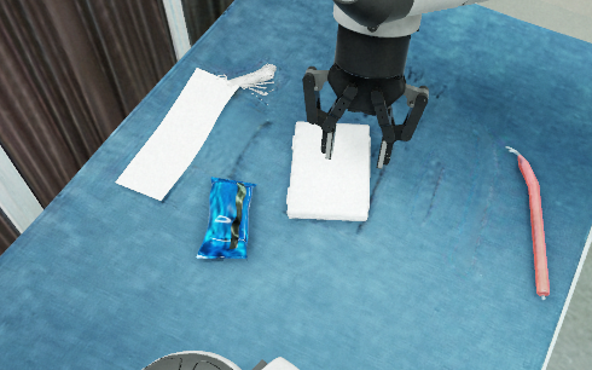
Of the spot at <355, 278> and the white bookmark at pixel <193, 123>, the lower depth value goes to the spot at <355, 278>.
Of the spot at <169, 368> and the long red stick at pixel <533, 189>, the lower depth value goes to the spot at <169, 368>.
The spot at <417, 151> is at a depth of 0.819 metres.
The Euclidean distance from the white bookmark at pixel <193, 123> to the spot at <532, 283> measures 0.470 metres.
